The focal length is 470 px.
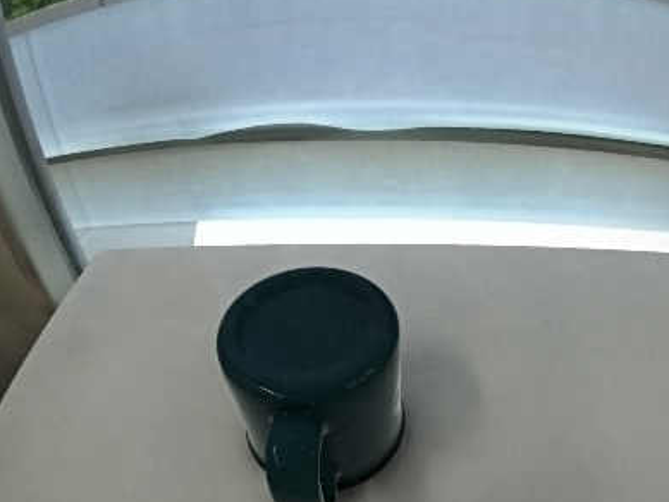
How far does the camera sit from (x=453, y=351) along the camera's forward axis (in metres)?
0.330

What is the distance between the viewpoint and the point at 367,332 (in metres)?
0.230

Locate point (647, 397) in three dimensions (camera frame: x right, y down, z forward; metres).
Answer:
(0.222, 0.101, 0.272)

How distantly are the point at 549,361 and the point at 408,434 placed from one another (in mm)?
121

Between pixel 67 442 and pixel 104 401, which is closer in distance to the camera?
pixel 67 442

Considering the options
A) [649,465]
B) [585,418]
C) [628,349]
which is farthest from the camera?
[628,349]

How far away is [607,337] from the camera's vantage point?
1.058 ft

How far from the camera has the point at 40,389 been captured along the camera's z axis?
33.1cm

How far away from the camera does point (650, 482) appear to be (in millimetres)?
221

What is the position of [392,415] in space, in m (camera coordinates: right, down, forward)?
(0.031, 0.090, 0.246)

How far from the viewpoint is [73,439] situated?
11.47 inches

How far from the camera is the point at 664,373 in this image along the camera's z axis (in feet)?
0.938

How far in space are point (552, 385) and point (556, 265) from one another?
14.2 centimetres

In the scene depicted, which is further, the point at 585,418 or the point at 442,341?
the point at 442,341

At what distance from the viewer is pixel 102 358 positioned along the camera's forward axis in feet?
1.162

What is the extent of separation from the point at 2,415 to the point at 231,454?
0.707 ft

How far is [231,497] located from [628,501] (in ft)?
0.798

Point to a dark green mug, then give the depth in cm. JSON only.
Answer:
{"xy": [317, 336], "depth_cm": 23.2}
